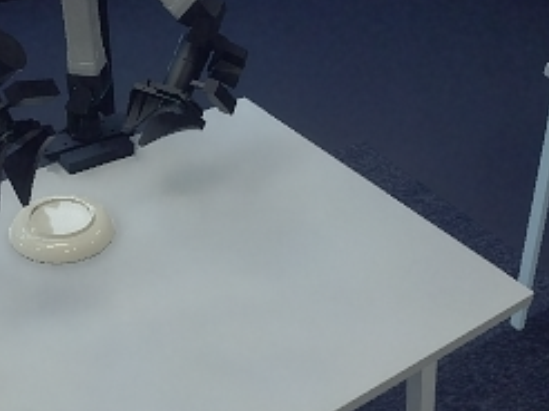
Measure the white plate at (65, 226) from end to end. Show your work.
Real span: about 17.9 cm
Edge pixels: (9, 228), (116, 228)
Span in pixels = 116 - 9 = 107 px
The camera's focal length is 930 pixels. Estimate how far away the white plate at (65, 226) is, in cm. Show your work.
Distance from the camera = focal length * real span / span in pixels = 930 * 17.9 / 107 = 155.6 cm
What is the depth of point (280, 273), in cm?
157.2
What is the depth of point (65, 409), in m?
1.32
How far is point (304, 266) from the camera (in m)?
1.59
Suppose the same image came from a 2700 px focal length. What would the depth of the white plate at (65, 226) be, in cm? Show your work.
Distance from the camera = focal length * real span / span in pixels = 2700 * 17.9 / 107 = 451.7 cm
